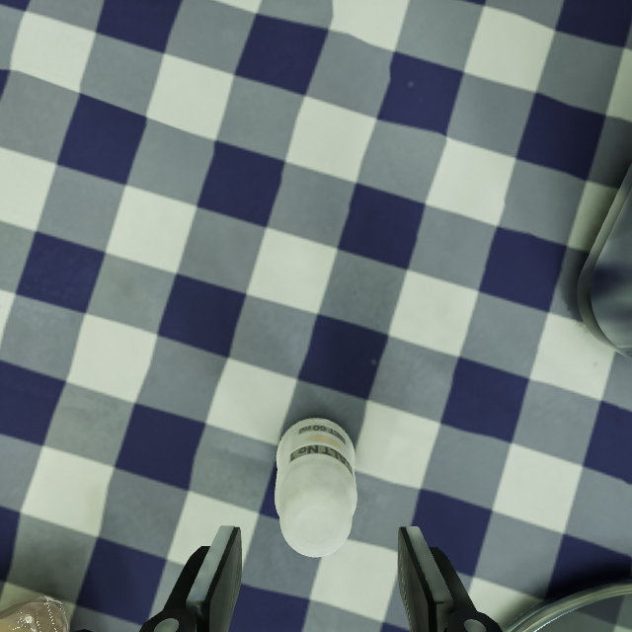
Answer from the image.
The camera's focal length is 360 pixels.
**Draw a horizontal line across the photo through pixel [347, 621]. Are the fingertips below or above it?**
above

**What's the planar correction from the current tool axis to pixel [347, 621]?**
right 1.7 centimetres, then down 9.3 centimetres

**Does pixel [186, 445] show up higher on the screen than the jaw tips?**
yes

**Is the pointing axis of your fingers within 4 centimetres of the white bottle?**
yes

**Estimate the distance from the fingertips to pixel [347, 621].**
about 12.4 centimetres

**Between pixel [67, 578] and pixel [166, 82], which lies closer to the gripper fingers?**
pixel [67, 578]

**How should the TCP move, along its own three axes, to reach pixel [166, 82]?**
left 9.0 centimetres, then up 22.2 centimetres, then forward 8.0 centimetres

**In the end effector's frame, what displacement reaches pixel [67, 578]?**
left 14.5 centimetres, then down 6.8 centimetres, then forward 8.1 centimetres

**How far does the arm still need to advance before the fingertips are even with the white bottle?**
about 1.2 centimetres

